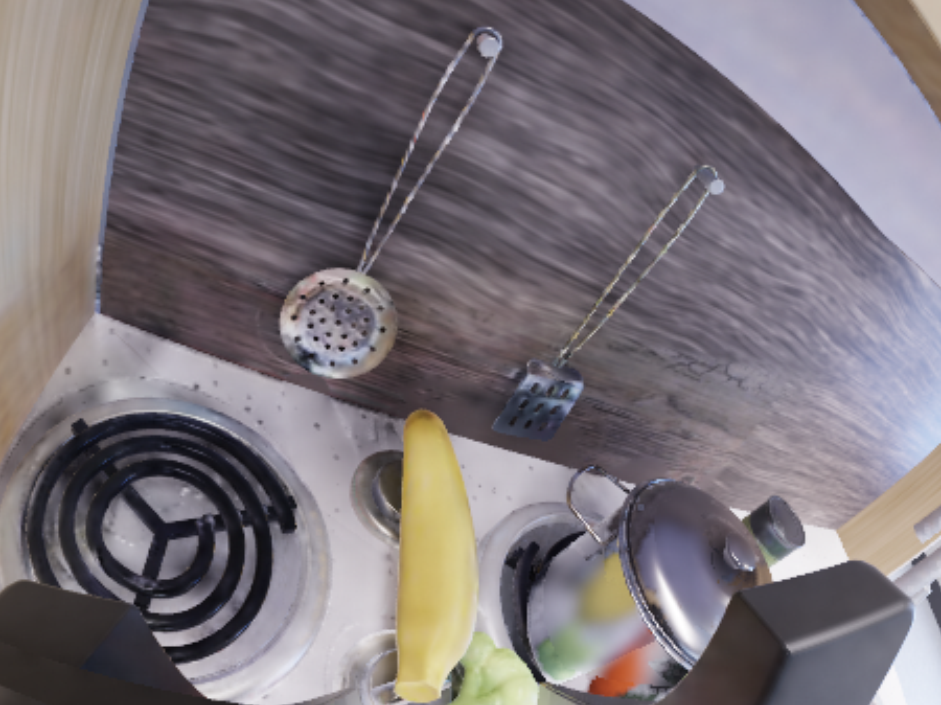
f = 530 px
The arm brings its fingertips to the hanging utensil at (567, 381) by translating the gripper 60 mm to the right, 57 mm up and 137 mm forward.
Pointing the fingers straight at the hanging slotted spoon at (369, 358) calls for a shift of 35 mm to the left and 71 mm up.
Centering the claw on the yellow banana at (442, 509) means moving it 2 mm to the left and 24 mm up.
